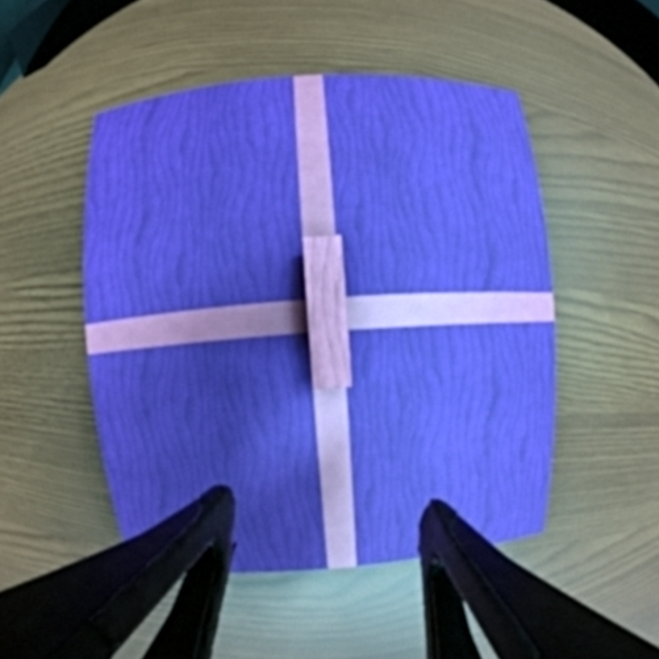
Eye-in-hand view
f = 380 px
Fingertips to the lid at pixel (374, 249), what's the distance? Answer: approx 11.3 centimeters
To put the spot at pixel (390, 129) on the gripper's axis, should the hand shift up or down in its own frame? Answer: Shift up.
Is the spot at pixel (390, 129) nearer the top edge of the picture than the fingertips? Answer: Yes.
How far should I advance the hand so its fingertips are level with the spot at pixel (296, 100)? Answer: That'd be 11.7 centimeters.
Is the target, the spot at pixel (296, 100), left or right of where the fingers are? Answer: It's left for the spot at pixel (296, 100).
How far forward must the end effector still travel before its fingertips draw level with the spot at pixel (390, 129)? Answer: The spot at pixel (390, 129) is 11.6 centimeters ahead.
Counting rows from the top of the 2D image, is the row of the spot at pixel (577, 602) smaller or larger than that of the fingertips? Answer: The row number is larger for the spot at pixel (577, 602).
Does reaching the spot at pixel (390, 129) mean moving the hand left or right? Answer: From what I can see, right.
